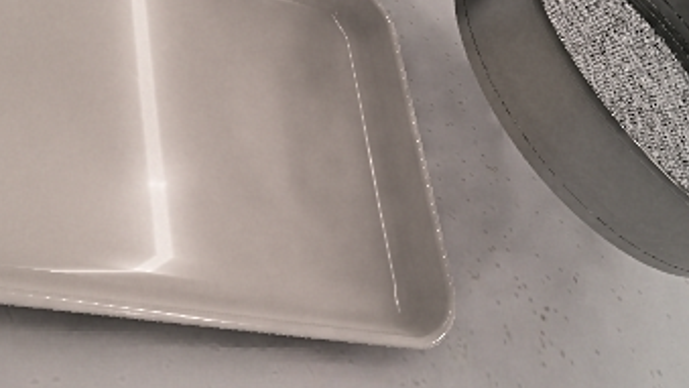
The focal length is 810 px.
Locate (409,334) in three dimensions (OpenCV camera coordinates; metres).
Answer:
(0.025, 0.056, 0.350)

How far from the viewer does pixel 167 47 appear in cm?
34.6

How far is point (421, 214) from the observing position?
38.6cm

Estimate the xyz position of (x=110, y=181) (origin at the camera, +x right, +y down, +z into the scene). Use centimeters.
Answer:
(-8.9, -0.4, 30.0)

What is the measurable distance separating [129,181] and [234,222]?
0.05 m

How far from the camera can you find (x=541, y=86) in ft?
1.12

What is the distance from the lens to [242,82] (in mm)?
366

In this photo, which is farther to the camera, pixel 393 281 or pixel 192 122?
pixel 393 281

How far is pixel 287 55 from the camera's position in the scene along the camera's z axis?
0.39 m

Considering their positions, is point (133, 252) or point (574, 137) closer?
point (133, 252)

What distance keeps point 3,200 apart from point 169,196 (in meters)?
0.07

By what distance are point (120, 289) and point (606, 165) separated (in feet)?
0.64

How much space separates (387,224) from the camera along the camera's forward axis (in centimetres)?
38.7

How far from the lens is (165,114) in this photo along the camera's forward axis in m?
0.33

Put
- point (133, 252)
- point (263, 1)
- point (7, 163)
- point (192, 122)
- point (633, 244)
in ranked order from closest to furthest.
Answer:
point (7, 163) < point (133, 252) < point (192, 122) < point (633, 244) < point (263, 1)

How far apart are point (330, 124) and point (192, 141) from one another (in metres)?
0.08

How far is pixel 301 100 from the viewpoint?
1.267 ft

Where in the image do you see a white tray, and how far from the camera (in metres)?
[139,128], 0.318 metres
